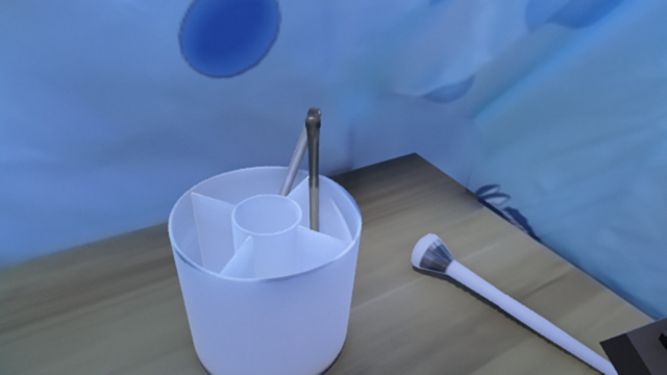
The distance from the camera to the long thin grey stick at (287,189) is 0.329 m.
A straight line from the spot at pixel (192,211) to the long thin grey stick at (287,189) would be 0.069 m long.
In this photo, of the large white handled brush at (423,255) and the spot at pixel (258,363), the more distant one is the large white handled brush at (423,255).
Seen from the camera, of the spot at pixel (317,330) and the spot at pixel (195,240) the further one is the spot at pixel (195,240).
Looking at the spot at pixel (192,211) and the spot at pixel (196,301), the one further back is the spot at pixel (192,211).
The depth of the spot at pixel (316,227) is 0.327 m.
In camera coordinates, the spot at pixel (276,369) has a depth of 0.281 m.
